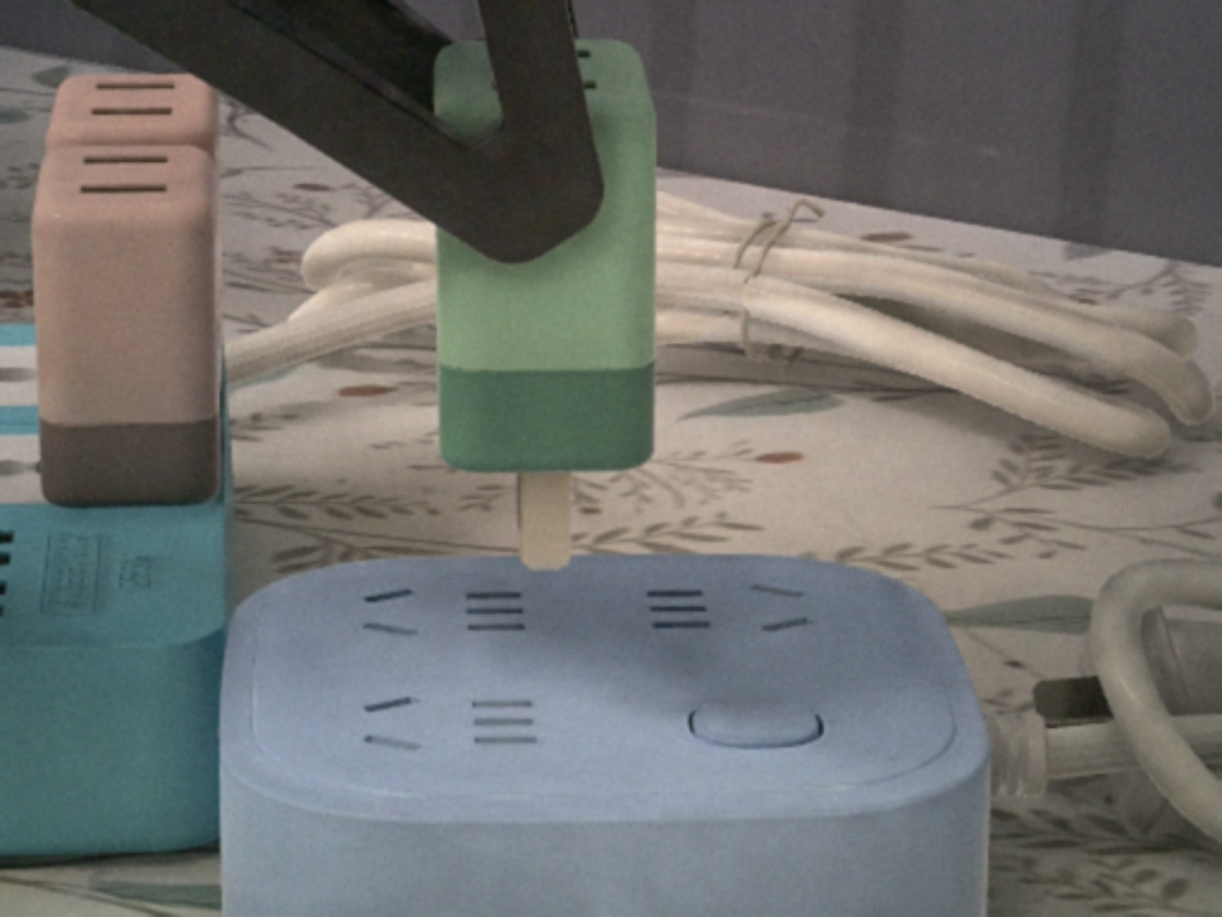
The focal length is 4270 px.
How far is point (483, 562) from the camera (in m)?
0.601
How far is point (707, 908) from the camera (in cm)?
51.9
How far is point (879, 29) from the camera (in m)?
0.970
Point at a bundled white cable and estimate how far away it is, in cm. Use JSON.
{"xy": [943, 299], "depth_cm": 75.8}
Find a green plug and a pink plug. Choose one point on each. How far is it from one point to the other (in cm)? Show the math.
Green plug: pixel (507, 347), depth ≈ 50.8 cm
Pink plug: pixel (137, 419), depth ≈ 61.7 cm
Offset across the image ≈ 5.7 cm
Depth offset = 61.7 - 50.8 = 10.9 cm
Distance = √(offset across the image² + depth offset²) = √(5.7² + 10.9²) = 12.3 cm
